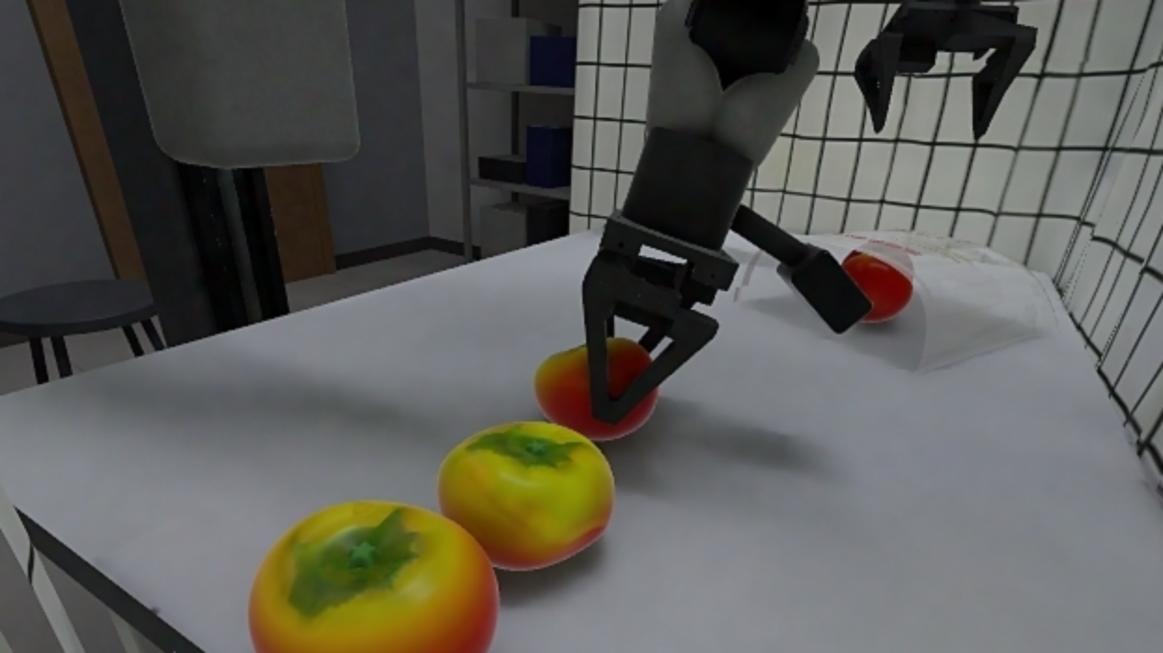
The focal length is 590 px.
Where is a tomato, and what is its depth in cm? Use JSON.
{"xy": [506, 489], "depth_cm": 22.3}
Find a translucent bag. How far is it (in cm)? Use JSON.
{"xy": [967, 297], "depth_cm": 48.6}
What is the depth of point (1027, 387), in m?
0.46
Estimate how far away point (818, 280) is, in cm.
29.5
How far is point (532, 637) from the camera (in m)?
0.22
